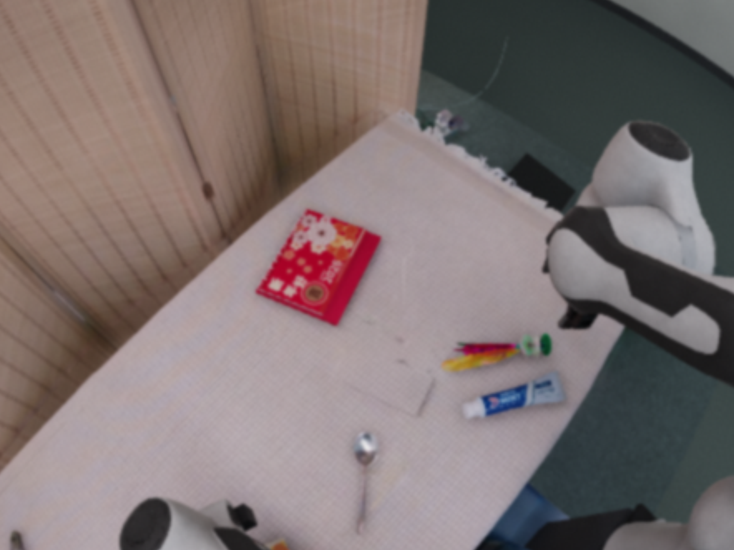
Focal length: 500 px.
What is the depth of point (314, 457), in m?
0.81
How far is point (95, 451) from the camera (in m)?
0.83
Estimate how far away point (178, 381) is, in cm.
87.5
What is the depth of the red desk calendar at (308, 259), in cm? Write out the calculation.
Actual span ≈ 17.2 cm
Opposite edges: (280, 246), (358, 284)
Span in pixels = √((358 − 280)² + (284 − 246)²) = 87 px
Depth = focal length × actual span / span in pixels = 500 × 17.2 / 87 = 98.9 cm
